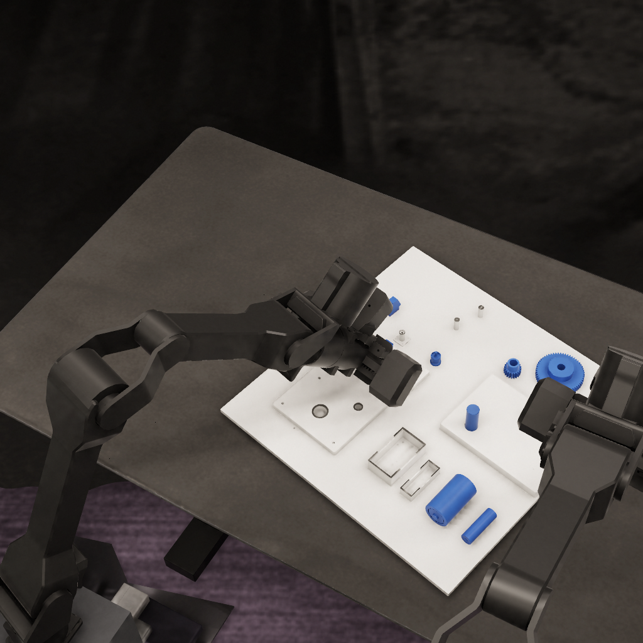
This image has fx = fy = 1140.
In this image, is the thick blue cylinder near 461,486 narrower than 0.08 metres?
yes

So how long's the thick blue cylinder near 461,486? Measure in m.
0.07 metres

